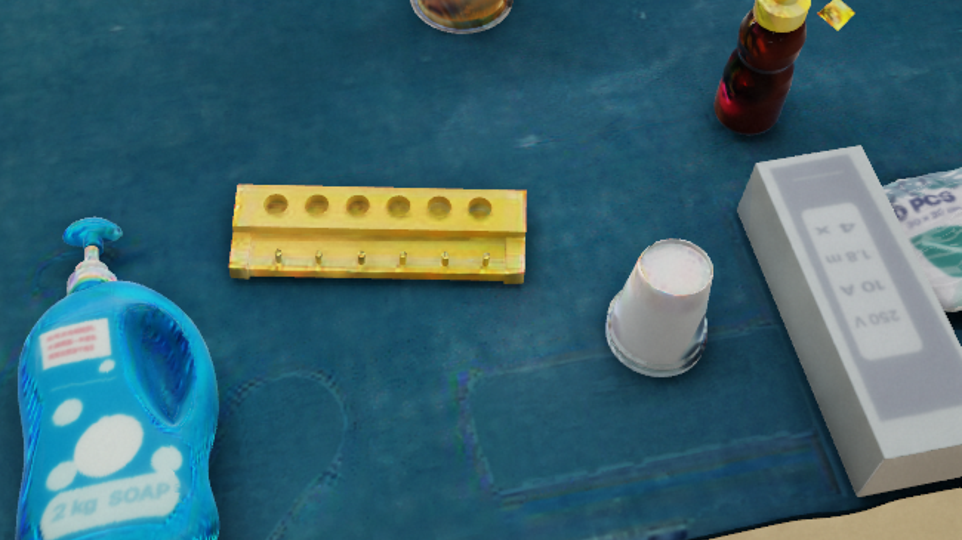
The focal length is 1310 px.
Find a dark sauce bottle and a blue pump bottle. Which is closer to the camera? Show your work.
Dark sauce bottle: pixel (758, 101), depth ≈ 102.9 cm
Blue pump bottle: pixel (92, 493), depth ≈ 84.2 cm
Compare the depths: 84.2 < 102.9
Closer to the camera: blue pump bottle
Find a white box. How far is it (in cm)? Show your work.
Pixel: (828, 250)
Edges: (797, 156), (934, 482)
Apparent span = √((934 - 797)² + (482 - 156)²) = 354 px
True span ≈ 25.6 cm
Depth = focal length × true span / apparent span = 1310 × 25.6 / 354 = 94.7 cm
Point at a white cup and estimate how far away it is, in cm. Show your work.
Pixel: (663, 298)
Edges: (652, 368), (666, 239)
Apparent span = √((666 - 652)² + (368 - 239)²) = 130 px
True span ≈ 9.6 cm
Depth = focal length × true span / apparent span = 1310 × 9.6 / 130 = 96.7 cm
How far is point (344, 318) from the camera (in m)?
0.985
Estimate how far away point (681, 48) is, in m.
1.122
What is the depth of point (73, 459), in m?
0.857
